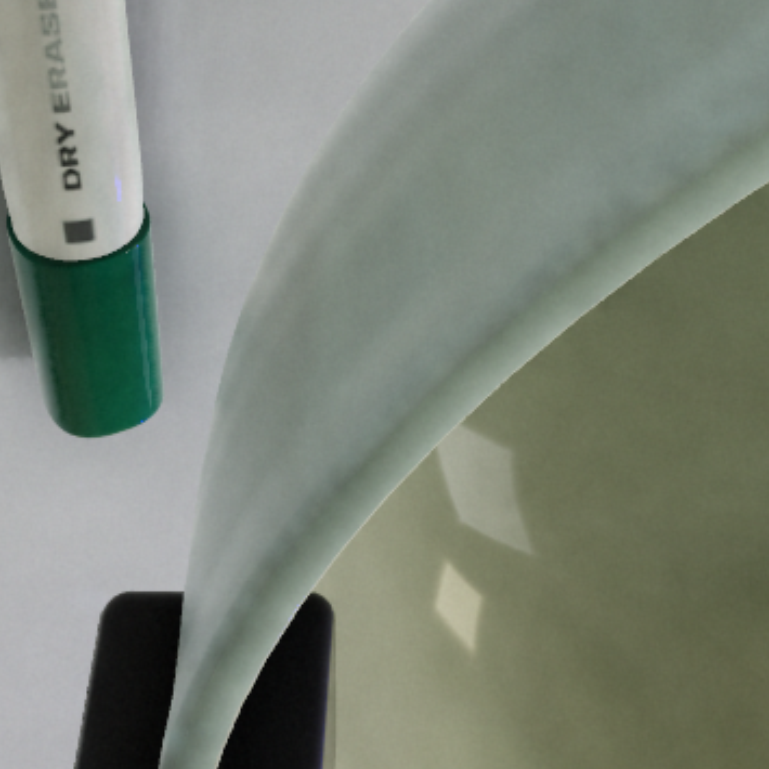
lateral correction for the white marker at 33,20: 2.7 centimeters to the left
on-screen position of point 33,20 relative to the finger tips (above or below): above
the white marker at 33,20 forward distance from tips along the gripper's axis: 7.9 centimeters
